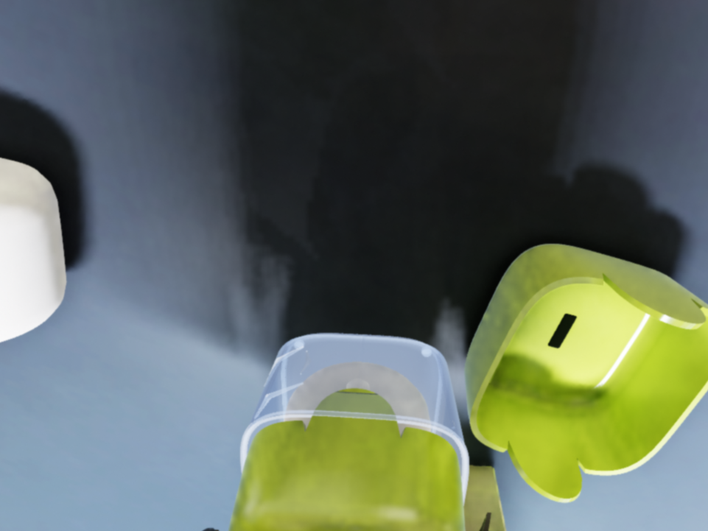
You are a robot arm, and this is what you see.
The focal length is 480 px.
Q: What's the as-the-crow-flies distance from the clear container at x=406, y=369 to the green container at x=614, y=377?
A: 5.4 centimetres
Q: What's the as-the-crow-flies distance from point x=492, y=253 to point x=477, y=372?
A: 2.7 centimetres
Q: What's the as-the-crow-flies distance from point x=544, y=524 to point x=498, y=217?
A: 10.4 centimetres
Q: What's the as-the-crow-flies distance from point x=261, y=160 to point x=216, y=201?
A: 1.5 centimetres
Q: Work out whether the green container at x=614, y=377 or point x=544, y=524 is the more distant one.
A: point x=544, y=524
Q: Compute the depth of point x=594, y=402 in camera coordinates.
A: 11.9 centimetres
